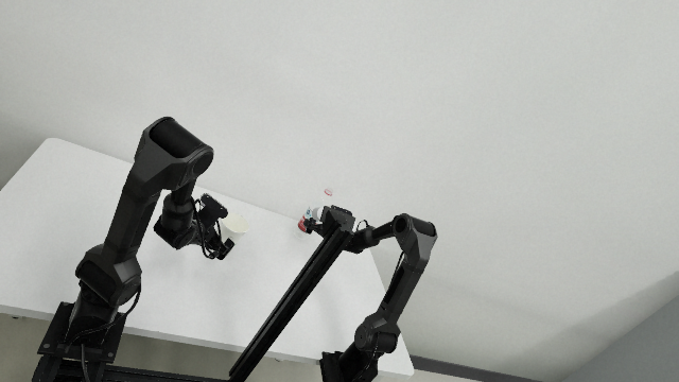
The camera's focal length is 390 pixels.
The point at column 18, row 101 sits 3.7 feet from the camera.
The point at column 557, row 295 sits 7.4 feet from the camera.
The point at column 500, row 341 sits 7.9 feet from the camera.
